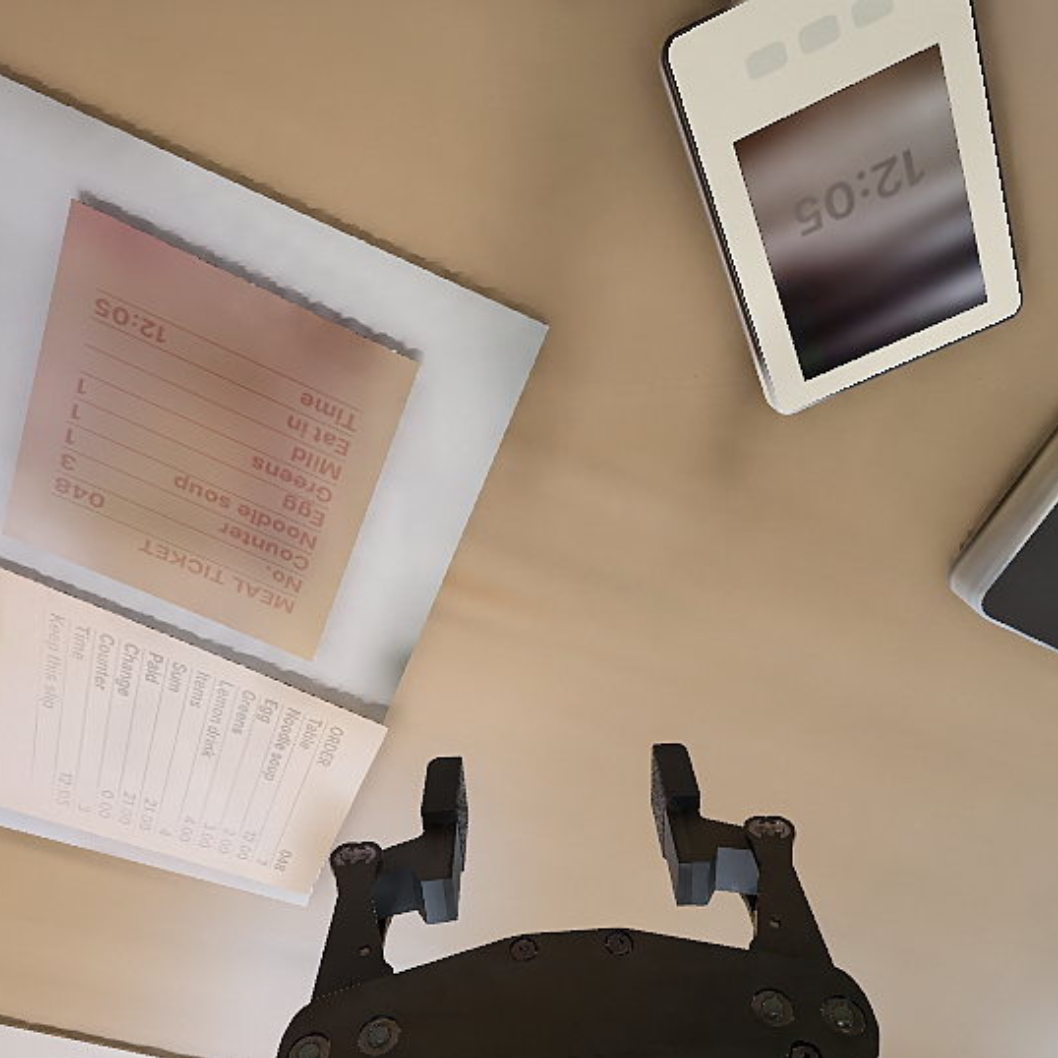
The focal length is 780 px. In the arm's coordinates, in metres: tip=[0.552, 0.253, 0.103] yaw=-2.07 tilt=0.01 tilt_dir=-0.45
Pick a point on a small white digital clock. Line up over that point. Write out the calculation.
Small white digital clock: at (850, 150)
Spot straight below the gripper: (549, 663)
Error right in the image: about 0.071 m
Error up in the image: about 0.132 m
Image right, in the arm's axes = (cos(yaw), sin(yaw)) = (cos(-2.07), sin(-2.07)) = (-0.479, -0.878)
Image up, in the arm's axes = (-sin(yaw), cos(yaw)) = (0.878, -0.479)
Move = error right * image right + error up * image up = 0.071 * (-0.479, -0.878) + 0.132 * (0.878, -0.479) = (0.082, -0.126) m
New position = tip + move = (0.552, 0.253) + (0.082, -0.126) = (0.634, 0.127) m
Length of the move = sqrt(0.082^2 + (-0.126)^2) = 0.150 m
Lined up already (within 0.02 m)? 0.150 >= 0.02, so no
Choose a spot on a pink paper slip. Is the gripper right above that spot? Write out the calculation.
Pink paper slip: at (235, 441)
Spot straight below the gripper: (549, 663)
Error right in the image: about -0.076 m
Error up in the image: about 0.074 m
Image right, in the arm's axes = (cos(yaw), sin(yaw)) = (cos(-2.07), sin(-2.07)) = (-0.479, -0.878)
Image up, in the arm's axes = (-sin(yaw), cos(yaw)) = (0.878, -0.479)
Move = error right * image right + error up * image up = -0.076 * (-0.479, -0.878) + 0.074 * (0.878, -0.479) = (0.101, 0.031) m
New position = tip + move = (0.552, 0.253) + (0.101, 0.031) = (0.653, 0.284) m
Length of the move = sqrt(0.101^2 + 0.031^2) = 0.106 m
Lined up (within 0.02 m)? 0.106 >= 0.02, so no
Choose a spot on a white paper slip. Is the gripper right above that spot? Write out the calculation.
White paper slip: at (266, 781)
Spot straight below the gripper: (549, 663)
Error right in the image: about -0.089 m
Error up in the image: about -0.034 m
Image right, in the arm's axes = (cos(yaw), sin(yaw)) = (cos(-2.07), sin(-2.07)) = (-0.479, -0.878)
Image up, in the arm's axes = (-sin(yaw), cos(yaw)) = (0.878, -0.479)
Move = error right * image right + error up * image up = -0.089 * (-0.479, -0.878) + (-0.034) * (0.878, -0.479) = (0.013, 0.094) m
New position = tip + move = (0.552, 0.253) + (0.013, 0.094) = (0.565, 0.347) m
Length of the move = sqrt(0.013^2 + 0.094^2) = 0.095 m
Lined up (within 0.02 m)? 0.095 >= 0.02, so no
